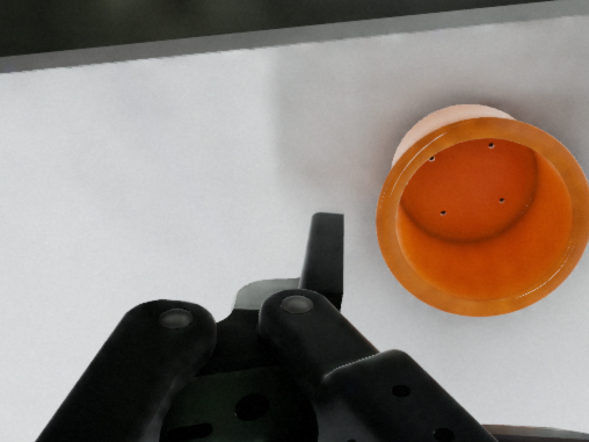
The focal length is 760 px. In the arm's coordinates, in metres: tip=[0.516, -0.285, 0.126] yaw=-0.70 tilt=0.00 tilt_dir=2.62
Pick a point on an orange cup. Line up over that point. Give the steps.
Orange cup: at (463, 265)
Spot straight below the gripper: (462, 187)
Gap right in the image ≈ 0.000 m
Gap up in the image ≈ -0.018 m
Image right, in the arm's axes = (cos(yaw), sin(yaw)) = (cos(-0.70), sin(-0.70)) = (0.765, -0.644)
Image up, in the arm's axes = (-sin(yaw), cos(yaw)) = (0.644, 0.765)
Move = gap right * image right + gap up * image up = 0.000 * (0.765, -0.644) + (-0.018) * (0.644, 0.765) = (-0.012, -0.014) m
Goal = tip + move = (0.516, -0.285) + (-0.012, -0.014) = (0.504, -0.299) m
Length of the move = sqrt((-0.012)^2 + (-0.014)^2) = 0.018 m
Lined up to begin with (within 0.02 m)? 0.018 < 0.02, so yes
